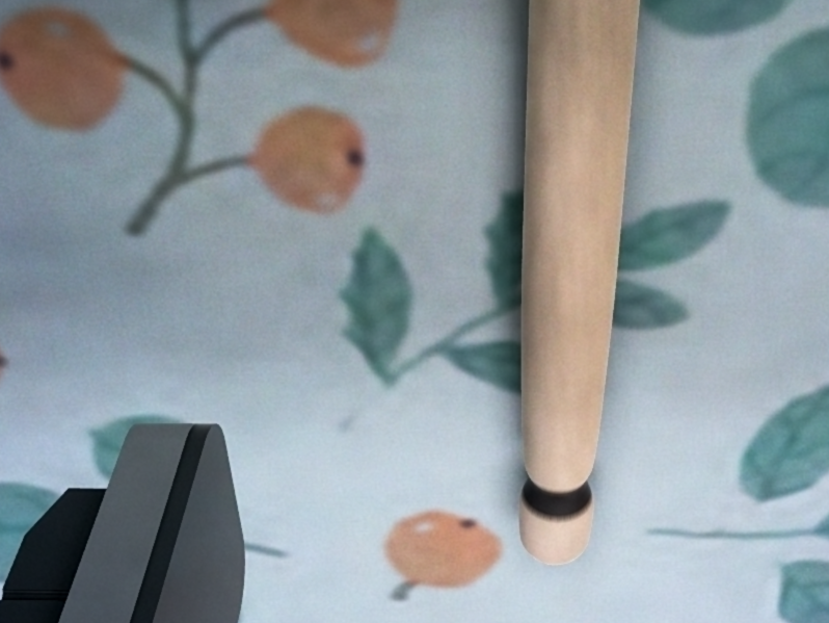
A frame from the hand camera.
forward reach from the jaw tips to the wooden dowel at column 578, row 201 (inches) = 3.7
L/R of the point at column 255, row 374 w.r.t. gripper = left
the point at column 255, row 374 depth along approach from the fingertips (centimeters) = 10.8
